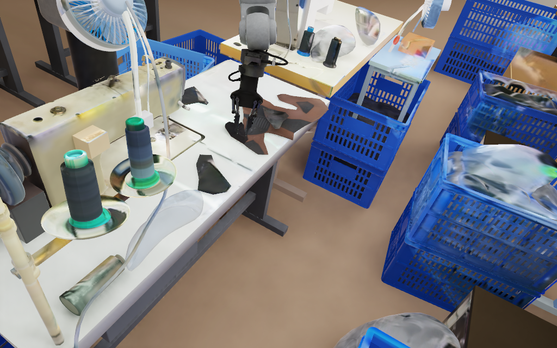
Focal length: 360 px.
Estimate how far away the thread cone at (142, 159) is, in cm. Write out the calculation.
True size ≈ 12.5 cm
Edges: (142, 118), (142, 189)
Apparent size = 189 - 118 = 71 px
Distance from the camera = focal length × true size / apparent size = 360 × 12.5 / 71 = 63.4 cm
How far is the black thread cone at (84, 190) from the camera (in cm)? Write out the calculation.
True size ≈ 12.0 cm
Edges: (78, 149), (91, 227)
Apparent size = √((91 - 78)² + (227 - 149)²) = 79 px
Distance from the camera = focal length × true size / apparent size = 360 × 12.0 / 79 = 54.7 cm
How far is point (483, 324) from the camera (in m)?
1.144
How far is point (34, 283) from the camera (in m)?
0.516
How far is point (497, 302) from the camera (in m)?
1.216
